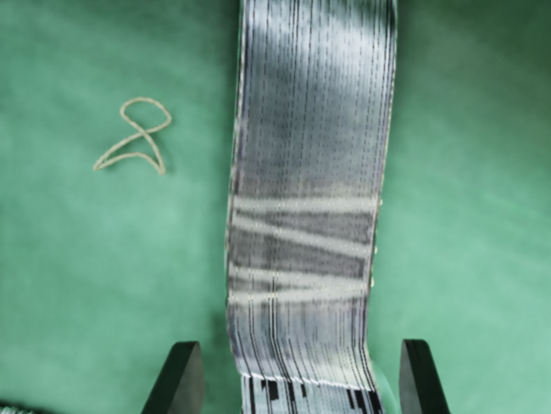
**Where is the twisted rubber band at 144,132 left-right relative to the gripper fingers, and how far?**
Left: 0.043 m

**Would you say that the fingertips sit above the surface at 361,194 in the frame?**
No

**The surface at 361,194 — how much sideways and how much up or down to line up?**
Right: 0.017 m, then up: 0.048 m

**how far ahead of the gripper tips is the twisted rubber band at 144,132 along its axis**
0.014 m

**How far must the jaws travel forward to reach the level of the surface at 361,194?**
0.005 m

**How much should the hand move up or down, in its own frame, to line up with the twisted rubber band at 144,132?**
Up: 0.063 m

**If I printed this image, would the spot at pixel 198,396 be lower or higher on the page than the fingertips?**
Lower

